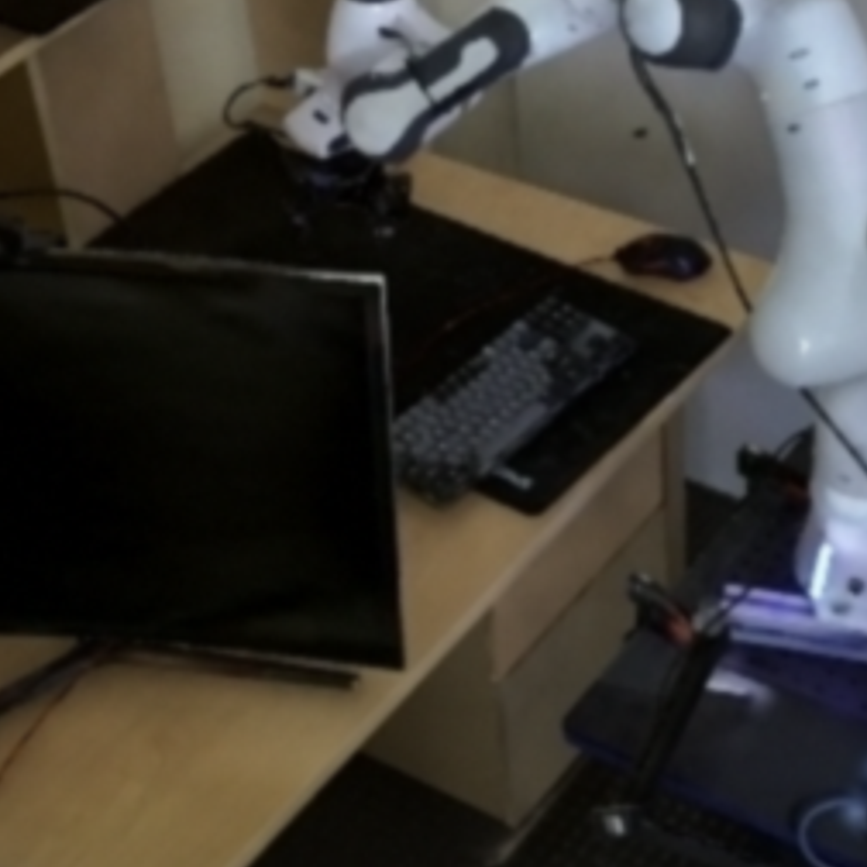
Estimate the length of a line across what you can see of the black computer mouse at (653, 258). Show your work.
Physical size ~ 12.3 cm
Edge pixels: (612, 258), (712, 258)
Size in pixels = 712 - 612 = 100 px
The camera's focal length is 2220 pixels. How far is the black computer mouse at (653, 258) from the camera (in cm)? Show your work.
Distance = focal length * physical size / size in pixels = 2220 * 12.3 / 100 = 273.1 cm
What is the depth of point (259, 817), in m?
2.161
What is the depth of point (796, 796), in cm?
214.9
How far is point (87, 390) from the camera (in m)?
2.014
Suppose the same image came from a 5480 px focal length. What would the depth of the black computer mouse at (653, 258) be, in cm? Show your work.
Distance = focal length * physical size / size in pixels = 5480 * 12.3 / 100 = 674.0 cm
